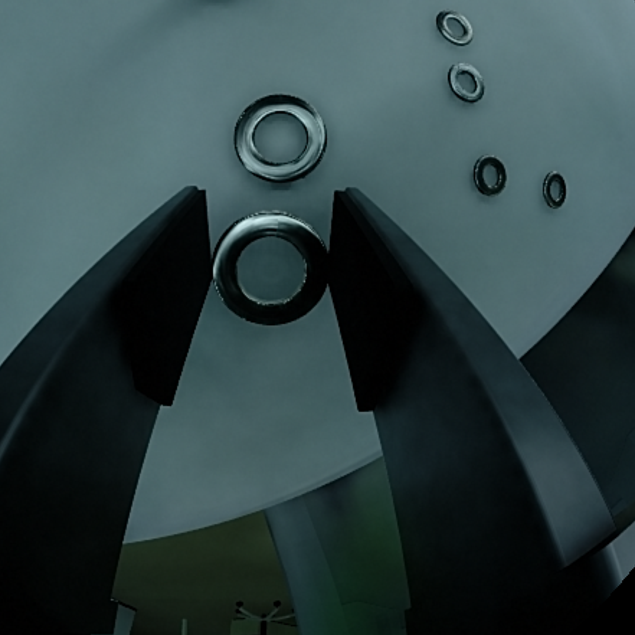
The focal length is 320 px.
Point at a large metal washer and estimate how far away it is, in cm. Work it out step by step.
Pixel: (304, 298)
Edges: (211, 267), (328, 267)
Size in pixels = 328 - 211 = 117 px
Real size ≈ 3.5 cm
Distance = focal length × real size / size in pixels = 320 × 3.5 / 117 = 9.6 cm
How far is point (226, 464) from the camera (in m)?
0.169
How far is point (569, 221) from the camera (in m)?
0.121
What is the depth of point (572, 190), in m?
0.115
